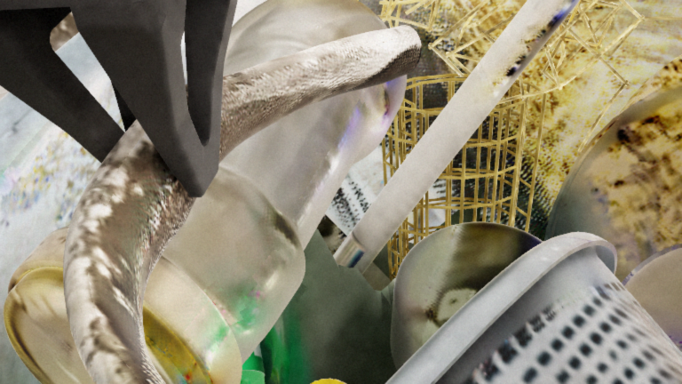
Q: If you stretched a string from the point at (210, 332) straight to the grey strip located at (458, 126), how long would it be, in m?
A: Approximately 0.167 meters.
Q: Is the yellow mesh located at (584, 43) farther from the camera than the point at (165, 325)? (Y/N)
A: Y.
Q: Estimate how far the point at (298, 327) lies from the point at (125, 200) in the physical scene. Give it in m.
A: Approximately 0.162 meters.
